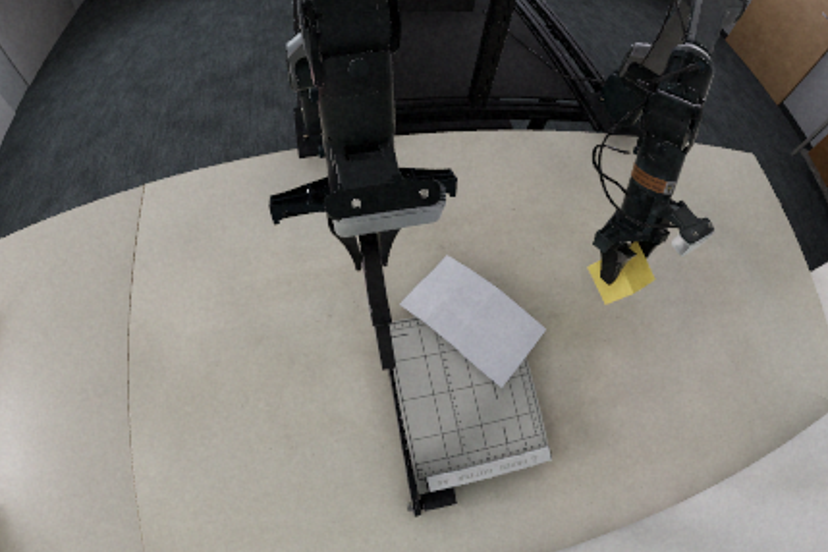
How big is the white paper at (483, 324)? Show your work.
Physical size: about 17.0 cm
Endpoints: (426, 278), (524, 358)
Size in pixels = sqrt((524 - 426)^2 + (358 - 278)^2) = 127 px
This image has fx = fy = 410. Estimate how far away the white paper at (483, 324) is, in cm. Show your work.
Distance from the camera = focal length * physical size / size in pixels = 410 * 17.0 / 127 = 54.9 cm
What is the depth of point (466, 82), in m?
0.722
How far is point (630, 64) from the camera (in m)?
0.543
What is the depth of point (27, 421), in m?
0.495
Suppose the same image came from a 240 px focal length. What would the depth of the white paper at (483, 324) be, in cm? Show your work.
Distance from the camera = focal length * physical size / size in pixels = 240 * 17.0 / 127 = 32.1 cm
